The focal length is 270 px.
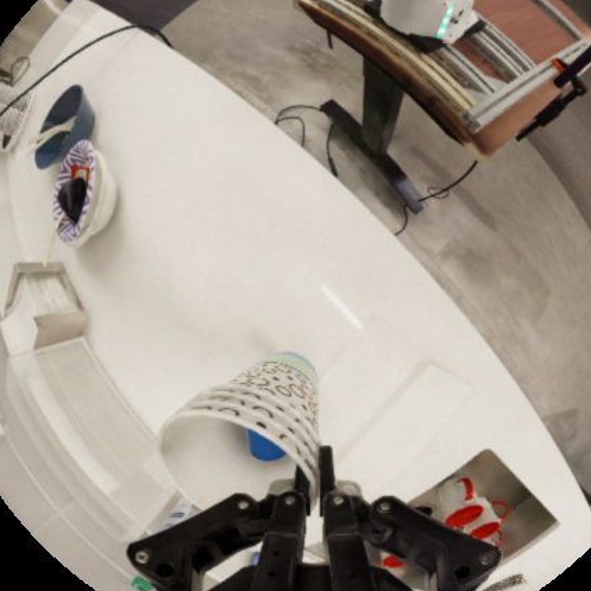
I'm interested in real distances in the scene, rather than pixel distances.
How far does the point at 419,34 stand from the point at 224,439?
24.75 inches

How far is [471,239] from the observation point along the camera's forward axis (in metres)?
1.002

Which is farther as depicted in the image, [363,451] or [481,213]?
[481,213]

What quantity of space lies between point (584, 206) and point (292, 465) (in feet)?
6.168

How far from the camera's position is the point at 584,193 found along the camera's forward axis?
2.634ft

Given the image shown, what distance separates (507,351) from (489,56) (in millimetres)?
1261

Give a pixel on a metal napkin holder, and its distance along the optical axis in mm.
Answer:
(46, 327), 281 mm

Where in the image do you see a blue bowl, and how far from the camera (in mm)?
(83, 120), 292 mm

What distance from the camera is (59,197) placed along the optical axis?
248mm

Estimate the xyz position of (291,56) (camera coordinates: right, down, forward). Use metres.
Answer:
(-0.054, -1.285, 1.041)

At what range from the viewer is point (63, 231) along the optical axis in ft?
0.984

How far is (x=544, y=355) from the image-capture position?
3.189ft

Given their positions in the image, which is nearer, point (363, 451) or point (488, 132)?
point (363, 451)

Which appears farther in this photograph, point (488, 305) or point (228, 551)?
point (488, 305)

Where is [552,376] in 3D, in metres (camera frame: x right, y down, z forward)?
(1.429, 0.513, 0.968)

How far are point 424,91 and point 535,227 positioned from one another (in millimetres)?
1115

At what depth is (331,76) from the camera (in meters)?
1.021

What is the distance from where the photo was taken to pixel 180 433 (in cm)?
13.7

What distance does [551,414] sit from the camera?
983 millimetres
